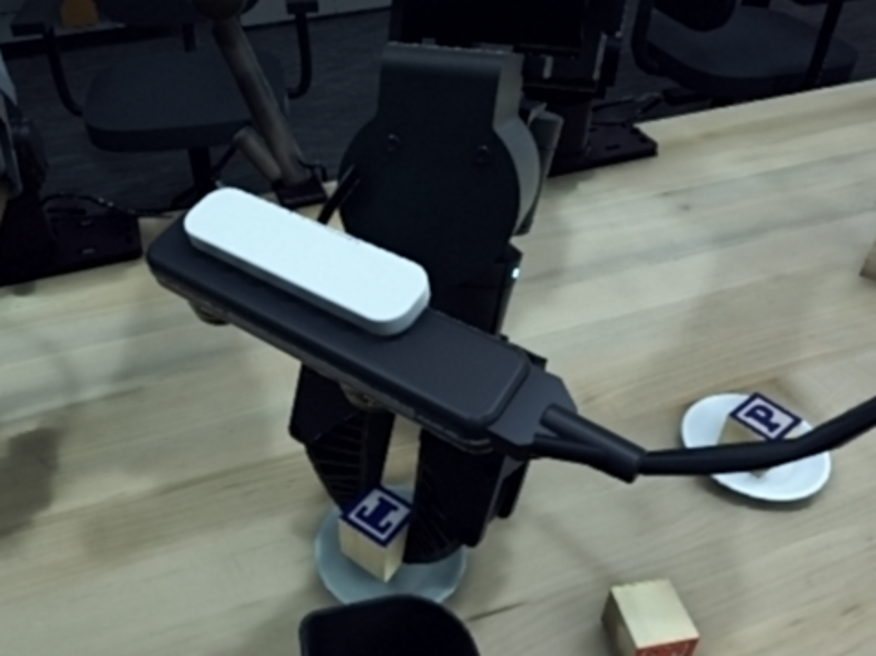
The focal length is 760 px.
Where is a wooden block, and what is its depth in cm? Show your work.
Pixel: (385, 530)
Edges: (355, 562), (401, 496)
Size in the image = √((401 - 355)² + (562 - 496)²) = 80 px
Actual size ≈ 4.1 cm
Distance = focal length × actual size / size in the image = 760 × 4.1 / 80 = 38.9 cm
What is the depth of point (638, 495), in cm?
43.4
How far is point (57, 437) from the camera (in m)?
0.485
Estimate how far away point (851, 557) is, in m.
0.399
